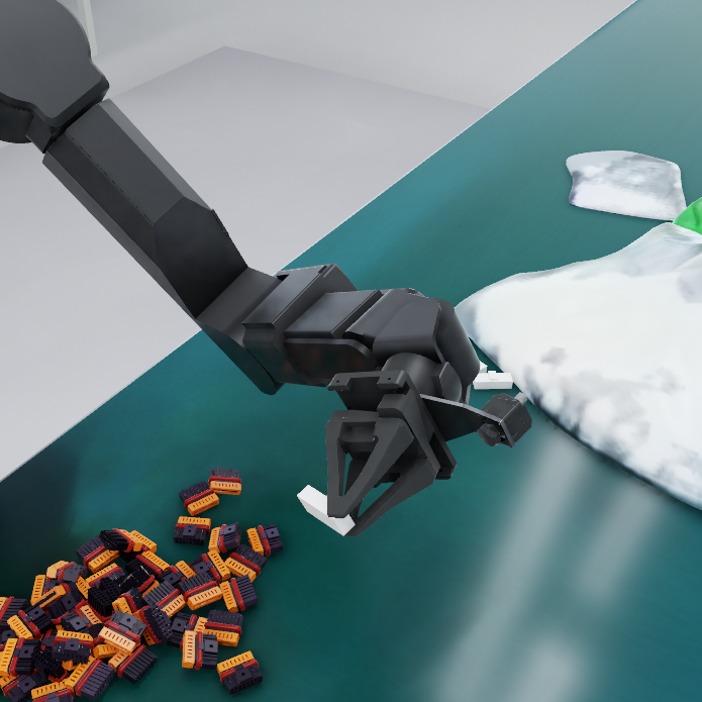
Question: Farther one, the flat white pouch at [656, 191] or the point at [310, 402]?
Answer: The flat white pouch at [656, 191]

Question: From this vantage point, how far off is the point at [303, 388]? Round it.
Answer: About 1.2 m

Question: How long would a straight line from the flat white pouch at [656, 191] to the white plastic bag at [691, 382] be? Round it.
Answer: About 0.6 m

Question: depth from camera for the white plastic bag at [691, 382]
Round it.
Answer: About 1.1 m

Question: Estimate the distance between the camera and the point at [558, 135]. Round it.
Answer: About 1.8 m

